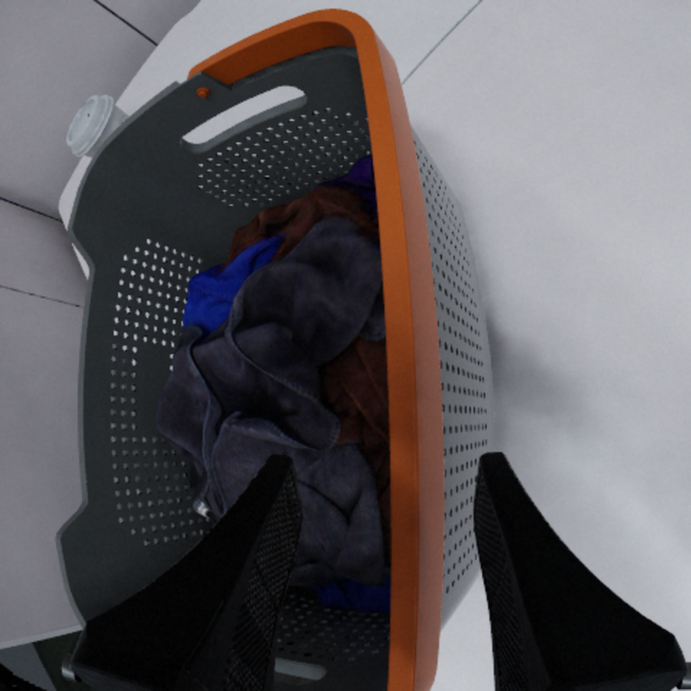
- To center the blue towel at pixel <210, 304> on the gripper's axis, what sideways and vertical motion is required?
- Aligning the claw with the blue towel at pixel <210, 304> in the gripper's own frame takes 14.6 cm left and 4.7 cm down.
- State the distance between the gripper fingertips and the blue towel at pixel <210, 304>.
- Around 26.6 cm to the blue towel at pixel <210, 304>.
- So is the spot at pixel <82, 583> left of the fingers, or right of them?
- Left for the spot at pixel <82, 583>.
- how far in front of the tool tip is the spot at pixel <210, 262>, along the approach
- 30.5 cm in the pointing direction.
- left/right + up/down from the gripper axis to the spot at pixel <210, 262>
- Aligning the claw with the spot at pixel <210, 262> in the tool frame takes 18.2 cm left and 4.2 cm down.
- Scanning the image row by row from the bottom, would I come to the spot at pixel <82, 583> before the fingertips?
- Yes.
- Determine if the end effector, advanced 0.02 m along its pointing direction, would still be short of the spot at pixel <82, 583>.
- yes
